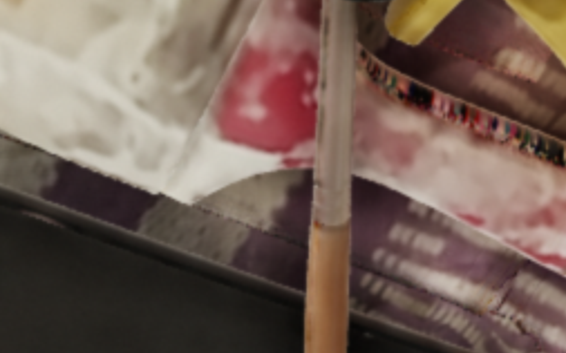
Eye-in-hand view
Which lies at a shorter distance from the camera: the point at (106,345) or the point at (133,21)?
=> the point at (133,21)
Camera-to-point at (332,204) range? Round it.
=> roughly 6 inches
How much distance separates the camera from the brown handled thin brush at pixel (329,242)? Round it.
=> roughly 6 inches
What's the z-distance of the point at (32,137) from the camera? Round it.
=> roughly 6 inches
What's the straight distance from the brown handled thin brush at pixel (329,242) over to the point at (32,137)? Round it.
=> roughly 2 inches
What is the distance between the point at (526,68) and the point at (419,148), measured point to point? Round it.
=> roughly 1 inch
